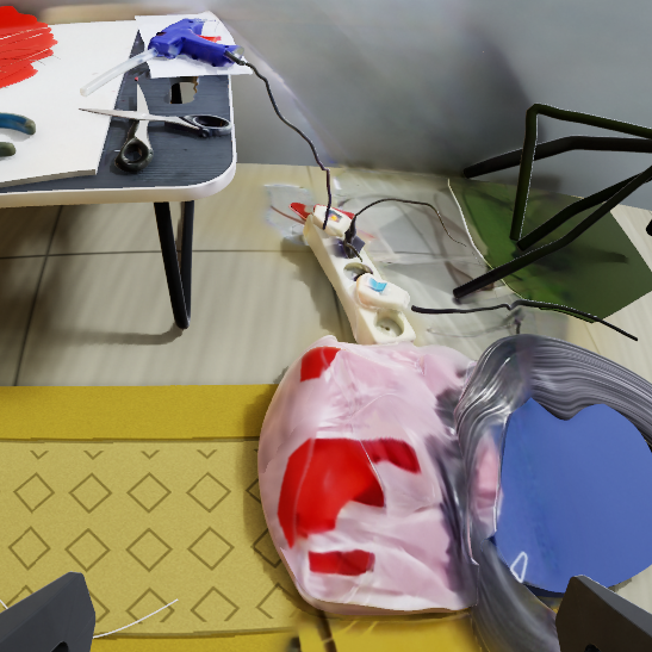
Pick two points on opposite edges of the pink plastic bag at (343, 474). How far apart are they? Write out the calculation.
True span ~ 21.0 cm
Edge pixels: (258, 475), (465, 474)
Span in the image = sqrt((465 - 258)**2 + (475 - 474)**2) = 207 px
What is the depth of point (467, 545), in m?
0.53
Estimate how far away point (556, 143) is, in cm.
91.2
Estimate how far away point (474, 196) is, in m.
0.96
